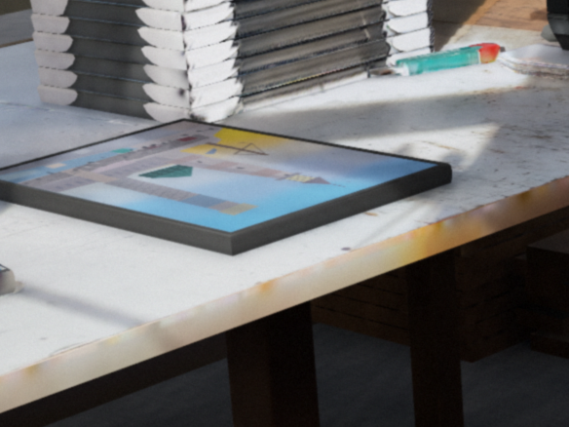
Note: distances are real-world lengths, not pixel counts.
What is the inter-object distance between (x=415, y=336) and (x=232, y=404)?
135.6 cm

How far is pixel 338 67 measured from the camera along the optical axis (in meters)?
2.098

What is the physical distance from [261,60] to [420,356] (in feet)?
3.782

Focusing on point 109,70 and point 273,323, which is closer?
point 273,323

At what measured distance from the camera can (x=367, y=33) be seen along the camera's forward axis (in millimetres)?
2122

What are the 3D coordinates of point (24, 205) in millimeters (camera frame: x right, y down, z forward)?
(-221, -7, 1730)

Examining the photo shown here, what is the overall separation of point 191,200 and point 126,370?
2.012 m

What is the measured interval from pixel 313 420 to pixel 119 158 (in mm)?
290

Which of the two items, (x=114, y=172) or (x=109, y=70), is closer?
(x=114, y=172)

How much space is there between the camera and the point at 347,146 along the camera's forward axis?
5.821ft

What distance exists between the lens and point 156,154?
180.9 centimetres

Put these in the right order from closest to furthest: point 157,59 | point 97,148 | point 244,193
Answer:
point 244,193
point 97,148
point 157,59

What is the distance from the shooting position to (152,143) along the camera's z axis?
1.851 metres

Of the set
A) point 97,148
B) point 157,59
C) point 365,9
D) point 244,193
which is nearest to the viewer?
point 244,193

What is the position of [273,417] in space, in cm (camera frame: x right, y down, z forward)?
(-0.9, 17.3, 172.0)

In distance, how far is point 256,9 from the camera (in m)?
2.006

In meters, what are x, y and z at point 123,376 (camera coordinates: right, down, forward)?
(-0.286, 0.289, 3.598)

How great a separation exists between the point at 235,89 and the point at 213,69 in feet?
0.114

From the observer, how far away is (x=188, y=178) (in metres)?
1.715

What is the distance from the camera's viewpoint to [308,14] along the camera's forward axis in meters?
2.055

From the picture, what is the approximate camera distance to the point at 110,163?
5.876 ft

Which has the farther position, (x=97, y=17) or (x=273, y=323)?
(x=97, y=17)

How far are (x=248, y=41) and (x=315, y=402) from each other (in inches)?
16.67
